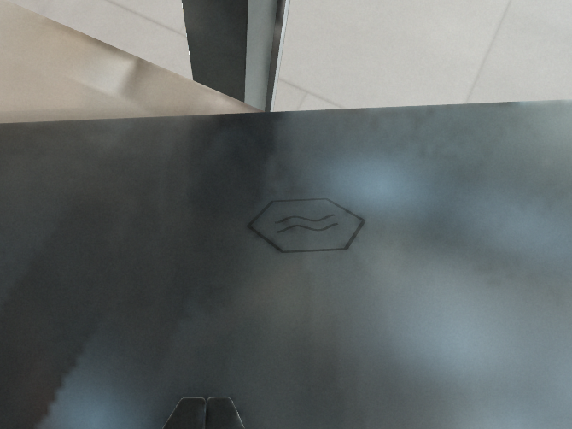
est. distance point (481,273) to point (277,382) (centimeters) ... 7
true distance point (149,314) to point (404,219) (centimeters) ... 10
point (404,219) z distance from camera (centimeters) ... 20
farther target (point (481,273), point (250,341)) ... point (481,273)
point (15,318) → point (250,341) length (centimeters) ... 7
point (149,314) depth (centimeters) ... 16
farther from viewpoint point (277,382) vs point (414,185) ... point (414,185)
